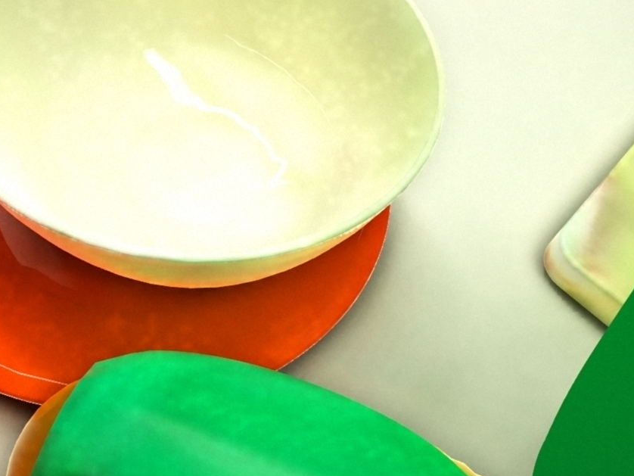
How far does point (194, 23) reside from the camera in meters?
0.158

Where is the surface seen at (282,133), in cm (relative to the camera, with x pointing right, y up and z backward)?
(-0.7, 2.2, -15.7)

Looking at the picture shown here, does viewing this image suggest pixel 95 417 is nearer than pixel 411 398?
Yes

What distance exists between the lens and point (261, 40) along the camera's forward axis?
15.9 cm

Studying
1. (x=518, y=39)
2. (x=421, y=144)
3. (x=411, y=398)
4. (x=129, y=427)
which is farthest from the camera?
(x=518, y=39)

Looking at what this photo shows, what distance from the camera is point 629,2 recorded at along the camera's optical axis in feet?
0.697

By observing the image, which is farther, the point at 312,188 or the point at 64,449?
the point at 312,188

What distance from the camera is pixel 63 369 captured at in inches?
4.85

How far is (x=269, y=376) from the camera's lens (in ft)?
0.333

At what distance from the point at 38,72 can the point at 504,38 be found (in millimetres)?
116

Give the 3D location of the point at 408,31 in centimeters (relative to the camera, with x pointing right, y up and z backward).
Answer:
(1.7, 3.8, -13.7)

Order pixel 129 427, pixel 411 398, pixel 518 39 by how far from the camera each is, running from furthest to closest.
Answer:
1. pixel 518 39
2. pixel 411 398
3. pixel 129 427

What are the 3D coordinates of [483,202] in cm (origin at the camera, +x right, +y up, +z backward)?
(3.7, 0.8, -16.7)

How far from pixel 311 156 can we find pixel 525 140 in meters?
0.058

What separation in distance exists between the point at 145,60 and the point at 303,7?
3.4 centimetres

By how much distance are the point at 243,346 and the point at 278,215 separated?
28mm

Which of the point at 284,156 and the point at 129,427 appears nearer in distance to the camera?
the point at 129,427

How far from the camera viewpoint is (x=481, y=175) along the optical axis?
0.560 feet

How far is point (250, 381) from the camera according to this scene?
0.326ft

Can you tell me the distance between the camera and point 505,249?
0.530ft

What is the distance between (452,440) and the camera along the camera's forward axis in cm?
13.8

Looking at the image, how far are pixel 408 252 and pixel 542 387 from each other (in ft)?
0.124
